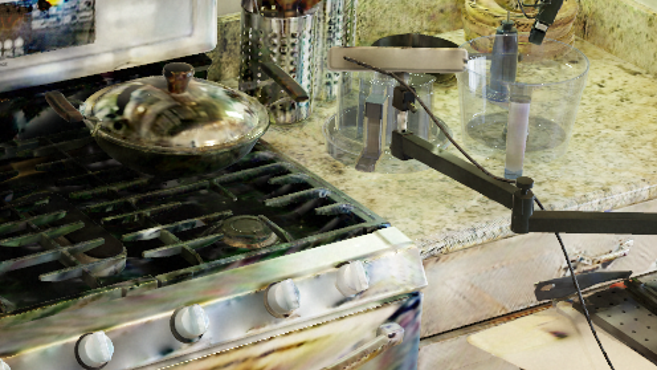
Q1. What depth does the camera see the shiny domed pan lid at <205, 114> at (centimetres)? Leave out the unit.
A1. 331

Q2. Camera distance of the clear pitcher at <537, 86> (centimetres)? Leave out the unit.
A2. 344

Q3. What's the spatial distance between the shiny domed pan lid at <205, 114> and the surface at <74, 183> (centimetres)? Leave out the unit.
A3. 21

